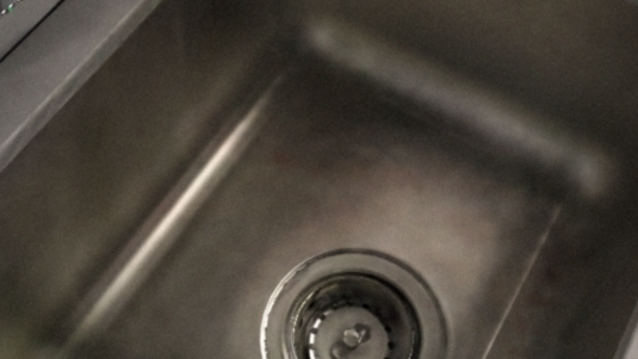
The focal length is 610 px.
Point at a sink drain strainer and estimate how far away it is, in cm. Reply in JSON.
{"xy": [350, 354], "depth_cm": 40.9}
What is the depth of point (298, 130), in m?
0.449
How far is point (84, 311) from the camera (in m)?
0.389
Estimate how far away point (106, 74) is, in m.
0.317
